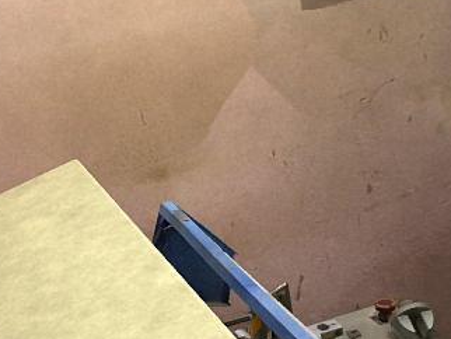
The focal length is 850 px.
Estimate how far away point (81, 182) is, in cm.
138.3
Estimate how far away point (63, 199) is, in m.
1.346
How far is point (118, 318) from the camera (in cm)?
96.8
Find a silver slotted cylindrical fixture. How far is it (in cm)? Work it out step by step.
Position in the image: (413, 313)
Edge pixels: (389, 320), (434, 320)
Apparent size = 434 - 389 = 45 px
True size ≈ 7.8 cm
Distance = focal length × true size / apparent size = 850 × 7.8 / 45 = 147.3 cm
